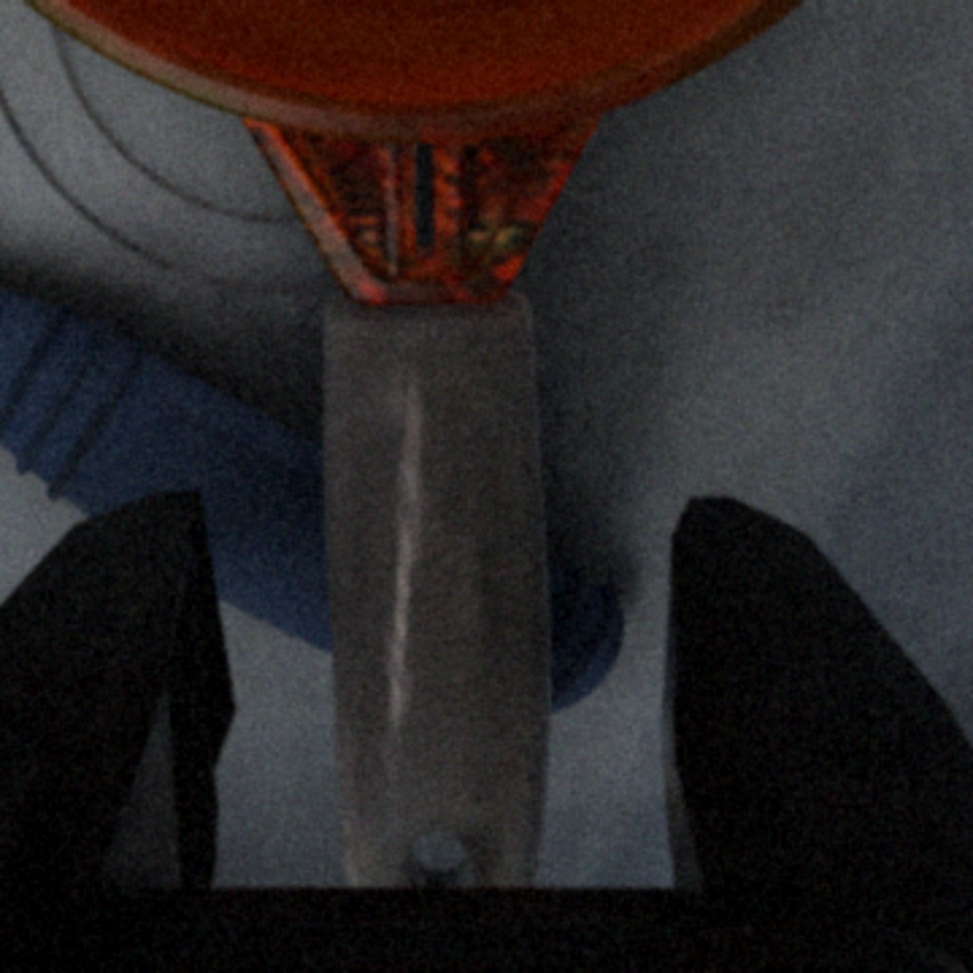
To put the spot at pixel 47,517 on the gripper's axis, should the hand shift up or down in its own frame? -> Down.
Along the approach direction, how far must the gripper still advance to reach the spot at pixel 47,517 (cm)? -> 4.2 cm.
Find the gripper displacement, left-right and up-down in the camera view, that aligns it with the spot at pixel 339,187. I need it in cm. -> Left by 0.9 cm / up by 3.6 cm.
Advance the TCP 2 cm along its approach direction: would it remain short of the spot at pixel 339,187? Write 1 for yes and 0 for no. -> 0
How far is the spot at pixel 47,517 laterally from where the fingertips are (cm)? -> Left by 4.8 cm.
